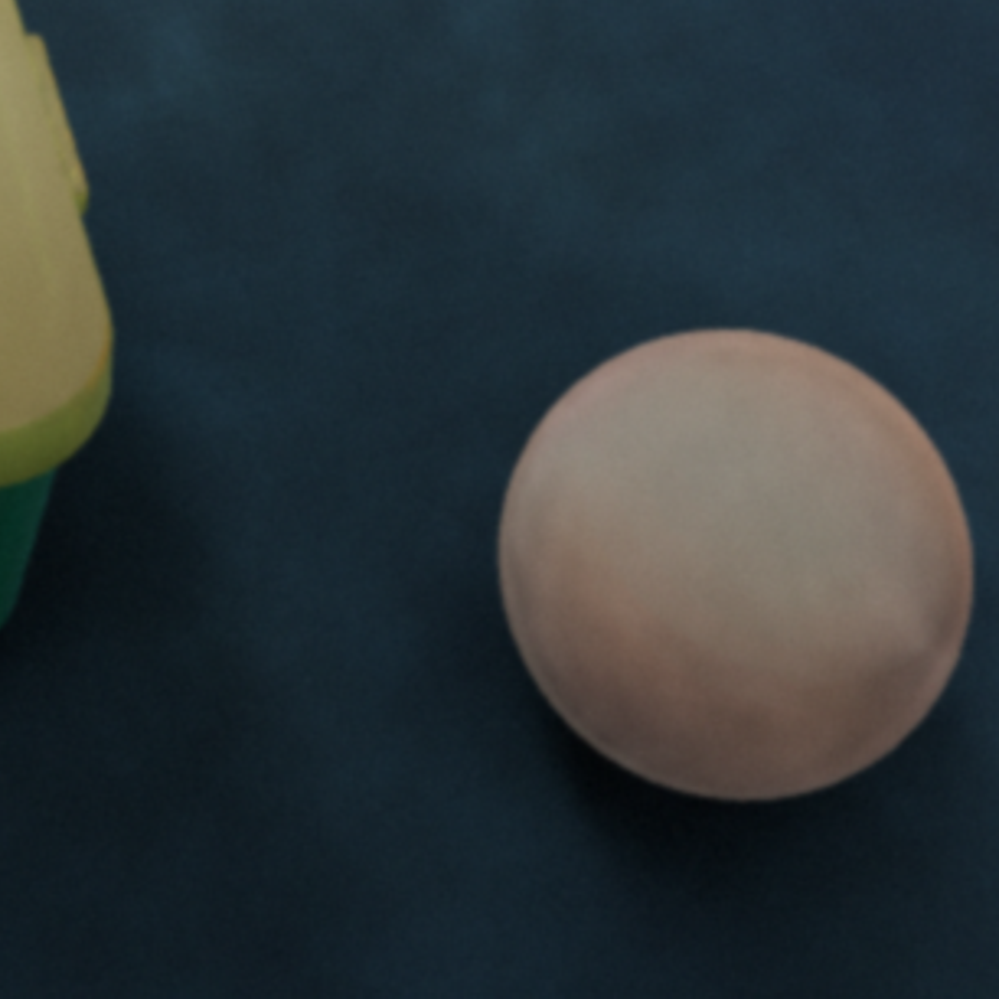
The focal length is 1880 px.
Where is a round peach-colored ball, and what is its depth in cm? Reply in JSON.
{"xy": [687, 625], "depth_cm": 22.5}
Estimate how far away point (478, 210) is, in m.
0.321
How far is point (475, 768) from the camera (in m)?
0.258
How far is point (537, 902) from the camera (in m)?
0.249
